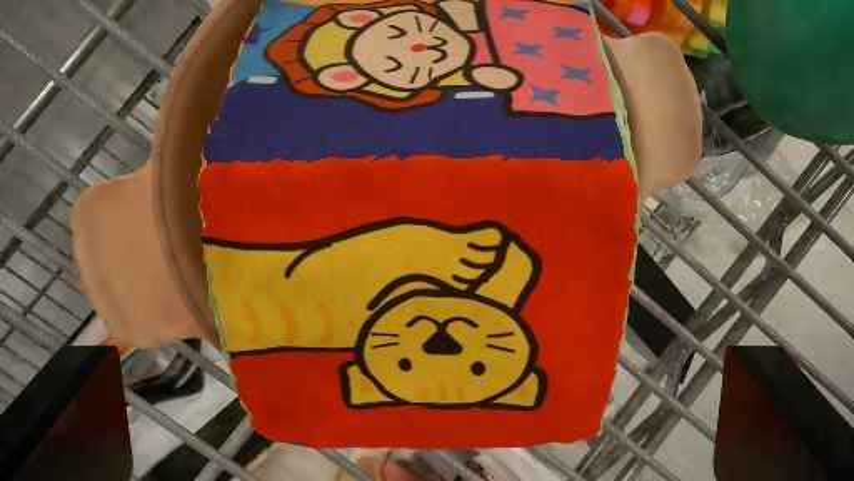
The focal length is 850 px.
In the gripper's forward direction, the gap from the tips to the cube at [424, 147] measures 2.2cm.
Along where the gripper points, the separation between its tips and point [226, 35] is 9.2cm.
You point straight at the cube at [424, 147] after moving 0.0cm right and 3.0cm up.
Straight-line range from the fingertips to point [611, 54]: 10.9cm.
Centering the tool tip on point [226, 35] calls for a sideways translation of 4.9cm left.
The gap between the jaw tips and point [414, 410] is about 4.8cm.
